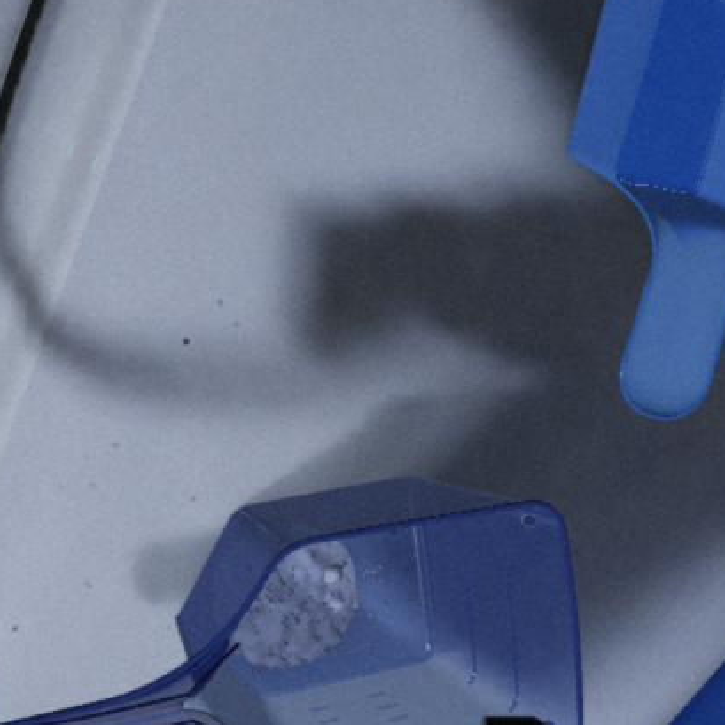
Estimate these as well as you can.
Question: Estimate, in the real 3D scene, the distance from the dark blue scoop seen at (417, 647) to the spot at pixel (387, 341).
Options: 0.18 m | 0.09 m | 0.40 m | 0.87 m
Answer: 0.09 m

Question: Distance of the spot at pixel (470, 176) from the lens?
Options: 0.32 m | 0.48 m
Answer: 0.32 m

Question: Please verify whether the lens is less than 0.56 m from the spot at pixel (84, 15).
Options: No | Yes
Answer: Yes

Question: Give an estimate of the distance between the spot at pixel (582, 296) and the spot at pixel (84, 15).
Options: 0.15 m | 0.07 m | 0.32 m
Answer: 0.15 m

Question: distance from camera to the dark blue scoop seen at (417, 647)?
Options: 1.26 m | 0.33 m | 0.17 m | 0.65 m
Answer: 0.33 m

